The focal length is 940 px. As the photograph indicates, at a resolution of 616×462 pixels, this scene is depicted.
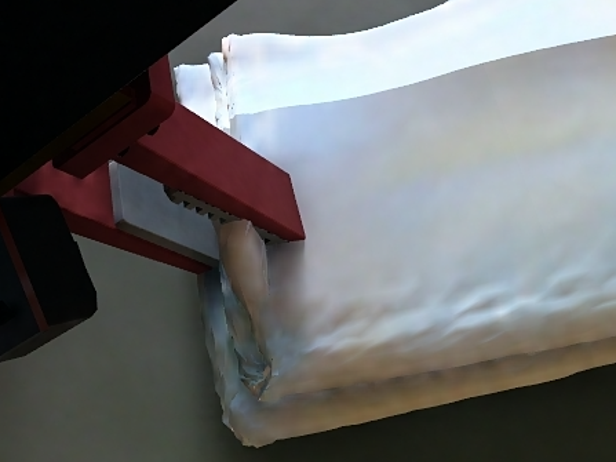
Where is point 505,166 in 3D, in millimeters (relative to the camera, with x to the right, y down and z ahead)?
(49, -16, 240)

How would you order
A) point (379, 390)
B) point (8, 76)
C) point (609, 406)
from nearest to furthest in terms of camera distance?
point (8, 76), point (379, 390), point (609, 406)

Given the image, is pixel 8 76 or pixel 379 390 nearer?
pixel 8 76

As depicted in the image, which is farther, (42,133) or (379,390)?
(379,390)

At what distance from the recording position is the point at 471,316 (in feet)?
0.729

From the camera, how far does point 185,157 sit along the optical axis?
198 millimetres

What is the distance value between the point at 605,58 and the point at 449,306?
82 mm

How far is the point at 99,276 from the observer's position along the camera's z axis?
0.295 metres

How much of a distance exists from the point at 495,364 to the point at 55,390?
0.428 ft

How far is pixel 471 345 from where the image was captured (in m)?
0.220

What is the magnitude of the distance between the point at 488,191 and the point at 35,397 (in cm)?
14.4

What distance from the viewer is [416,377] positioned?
0.223m

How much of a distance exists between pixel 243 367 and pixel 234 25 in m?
0.165

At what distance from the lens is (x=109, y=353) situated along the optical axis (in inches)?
11.11

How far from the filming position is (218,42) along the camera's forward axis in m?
0.344

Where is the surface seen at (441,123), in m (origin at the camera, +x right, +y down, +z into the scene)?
(0.034, -0.028, 0.249)

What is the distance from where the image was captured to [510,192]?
9.29 inches
